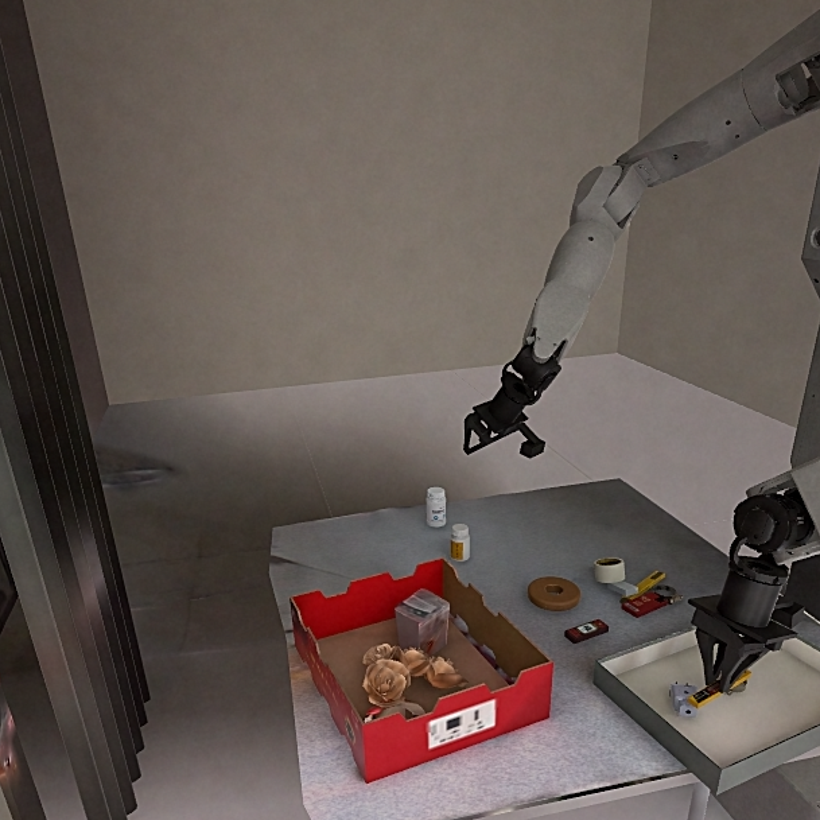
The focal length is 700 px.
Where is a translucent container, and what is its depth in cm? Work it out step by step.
Pixel: (420, 626)
Edges: (395, 620), (448, 624)
Apparent size = √((448 - 395)² + (624 - 620)²) = 53 px
Actual size ≈ 7.9 cm
Distance from the camera = focal length · actual size / apparent size = 700 · 7.9 / 53 = 104.3 cm
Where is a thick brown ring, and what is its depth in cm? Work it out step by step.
Pixel: (537, 590)
Edges: (527, 593), (581, 593)
Apparent size = 581 - 527 = 54 px
Actual size ≈ 8.6 cm
Distance from the camera = focal length · actual size / apparent size = 700 · 8.6 / 54 = 111.5 cm
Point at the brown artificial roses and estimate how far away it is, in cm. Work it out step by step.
Pixel: (381, 683)
Edges: (363, 681), (445, 658)
Apparent size = √((445 - 363)² + (681 - 658)²) = 85 px
Actual size ≈ 11.7 cm
Distance from the camera = focal length · actual size / apparent size = 700 · 11.7 / 85 = 96.4 cm
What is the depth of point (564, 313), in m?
1.208
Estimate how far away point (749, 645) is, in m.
0.808
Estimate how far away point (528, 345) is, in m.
1.218
